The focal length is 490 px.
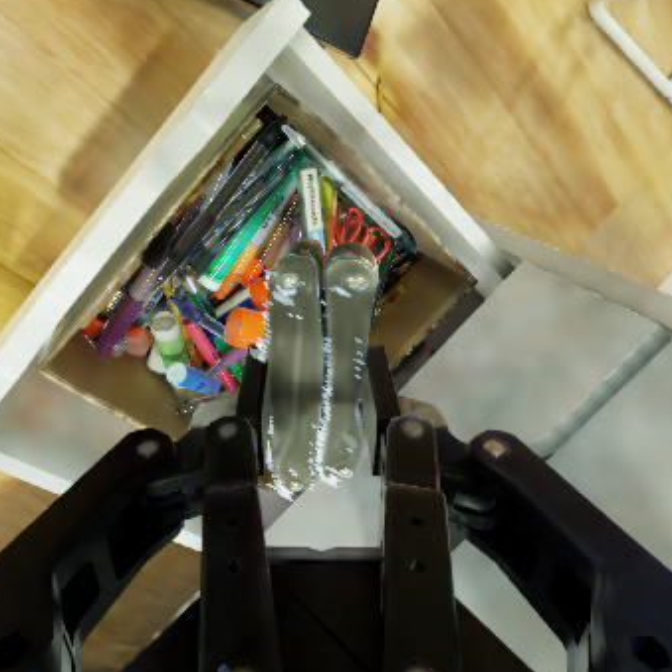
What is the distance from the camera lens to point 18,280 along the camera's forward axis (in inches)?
26.10

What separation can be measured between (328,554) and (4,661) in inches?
2.17

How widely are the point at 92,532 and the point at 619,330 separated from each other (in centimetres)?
25.5

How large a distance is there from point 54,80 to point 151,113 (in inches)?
4.74

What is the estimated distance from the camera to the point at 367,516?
1.015 feet

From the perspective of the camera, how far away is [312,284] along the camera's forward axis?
0.135m

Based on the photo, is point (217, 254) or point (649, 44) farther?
point (649, 44)

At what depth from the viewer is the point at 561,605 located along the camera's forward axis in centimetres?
10.9

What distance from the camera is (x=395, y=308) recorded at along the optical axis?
0.415 meters

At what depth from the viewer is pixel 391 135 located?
0.935ft

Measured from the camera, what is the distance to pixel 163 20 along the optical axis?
0.577 m

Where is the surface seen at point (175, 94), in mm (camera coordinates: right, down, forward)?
(-222, -332, 619)

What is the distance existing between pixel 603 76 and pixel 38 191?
2.952ft

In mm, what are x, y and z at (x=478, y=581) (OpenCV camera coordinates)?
(66, 116, 252)

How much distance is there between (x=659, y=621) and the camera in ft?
0.285

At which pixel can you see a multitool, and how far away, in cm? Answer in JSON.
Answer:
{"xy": [318, 437], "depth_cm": 16.9}
